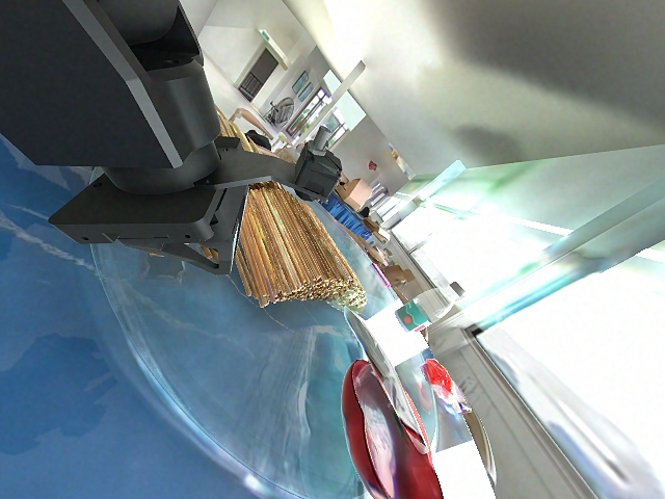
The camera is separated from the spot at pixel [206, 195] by 0.107 m.
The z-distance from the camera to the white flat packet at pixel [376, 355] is 0.304 m.
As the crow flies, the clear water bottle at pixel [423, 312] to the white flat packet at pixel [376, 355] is 0.190 m.
